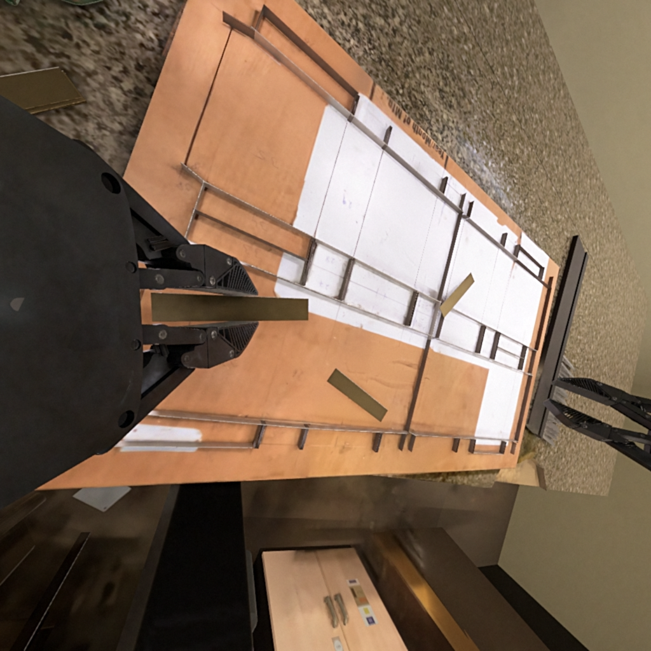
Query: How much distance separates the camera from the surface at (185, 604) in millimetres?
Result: Depth: 300 millimetres.
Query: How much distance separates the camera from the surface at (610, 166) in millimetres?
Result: Depth: 798 millimetres.
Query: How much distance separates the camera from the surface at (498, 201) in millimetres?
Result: Depth: 483 millimetres.
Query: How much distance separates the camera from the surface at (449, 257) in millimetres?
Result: Depth: 393 millimetres.
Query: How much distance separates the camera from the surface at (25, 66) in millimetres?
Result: Depth: 178 millimetres.
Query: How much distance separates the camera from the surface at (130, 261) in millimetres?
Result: Depth: 63 millimetres.
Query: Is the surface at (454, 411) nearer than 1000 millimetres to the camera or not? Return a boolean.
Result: True
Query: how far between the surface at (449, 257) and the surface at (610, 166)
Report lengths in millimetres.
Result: It comes to 1073 millimetres.
